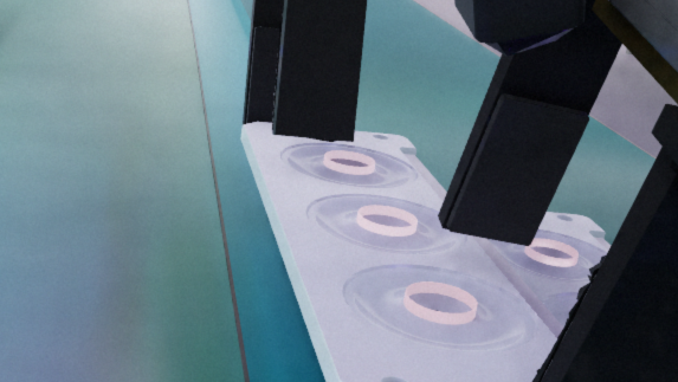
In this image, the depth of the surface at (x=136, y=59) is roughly 66.1 cm.
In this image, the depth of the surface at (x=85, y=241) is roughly 36.4 cm.
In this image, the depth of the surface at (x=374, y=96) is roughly 67.1 cm.
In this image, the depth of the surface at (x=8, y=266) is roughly 33.4 cm.
